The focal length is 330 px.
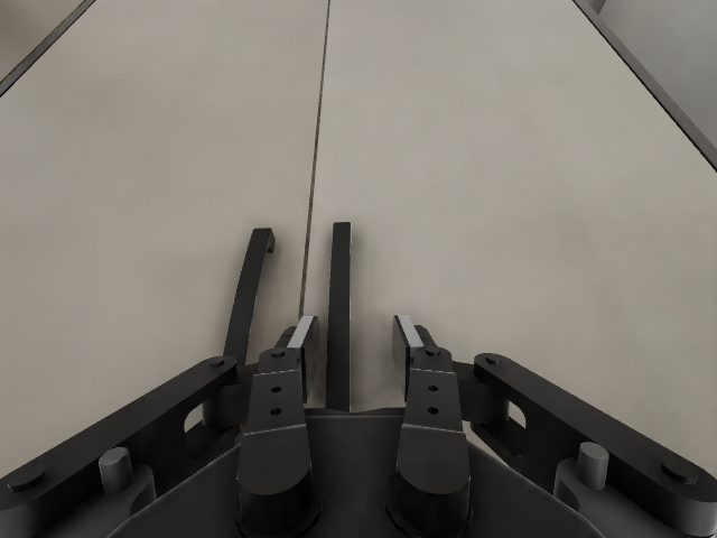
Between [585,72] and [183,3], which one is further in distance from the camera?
[183,3]

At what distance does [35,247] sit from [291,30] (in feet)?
1.023

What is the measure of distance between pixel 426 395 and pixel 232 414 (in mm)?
63

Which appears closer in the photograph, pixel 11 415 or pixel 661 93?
pixel 11 415

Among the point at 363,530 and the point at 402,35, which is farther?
the point at 402,35

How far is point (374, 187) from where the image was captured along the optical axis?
230mm

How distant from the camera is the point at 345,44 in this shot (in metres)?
0.339

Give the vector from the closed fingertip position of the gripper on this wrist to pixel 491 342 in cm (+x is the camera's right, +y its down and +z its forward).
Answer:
(6.9, 0.5, 1.8)

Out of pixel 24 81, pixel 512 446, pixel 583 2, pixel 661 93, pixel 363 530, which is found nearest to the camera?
pixel 363 530

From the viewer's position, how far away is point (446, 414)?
72 millimetres

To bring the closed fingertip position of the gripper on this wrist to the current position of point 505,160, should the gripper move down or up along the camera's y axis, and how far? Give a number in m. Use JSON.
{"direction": "up", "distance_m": 0.111}

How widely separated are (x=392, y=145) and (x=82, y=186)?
225 millimetres

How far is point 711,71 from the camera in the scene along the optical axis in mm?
419

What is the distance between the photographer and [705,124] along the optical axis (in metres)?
0.428

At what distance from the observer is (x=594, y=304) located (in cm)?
18.0

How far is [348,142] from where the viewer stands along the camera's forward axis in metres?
0.256

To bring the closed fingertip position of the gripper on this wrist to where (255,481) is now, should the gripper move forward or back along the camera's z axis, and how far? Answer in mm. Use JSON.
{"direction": "back", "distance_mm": 100}

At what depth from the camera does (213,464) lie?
0.221 feet

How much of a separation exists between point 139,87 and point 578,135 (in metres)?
0.376

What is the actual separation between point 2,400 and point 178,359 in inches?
3.20

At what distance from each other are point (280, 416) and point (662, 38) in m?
0.720

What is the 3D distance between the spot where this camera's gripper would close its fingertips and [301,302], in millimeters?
51

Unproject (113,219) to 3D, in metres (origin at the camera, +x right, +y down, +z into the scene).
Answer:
(-0.161, -0.033, 0.219)

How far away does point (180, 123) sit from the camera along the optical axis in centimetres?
27.3

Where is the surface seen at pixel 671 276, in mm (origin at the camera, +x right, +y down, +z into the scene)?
(177, 4, 189)

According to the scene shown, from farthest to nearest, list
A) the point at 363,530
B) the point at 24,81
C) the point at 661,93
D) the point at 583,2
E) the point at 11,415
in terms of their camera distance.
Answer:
the point at 583,2
the point at 24,81
the point at 661,93
the point at 11,415
the point at 363,530

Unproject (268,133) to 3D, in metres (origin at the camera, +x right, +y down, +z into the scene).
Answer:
(-0.071, -0.107, 0.264)
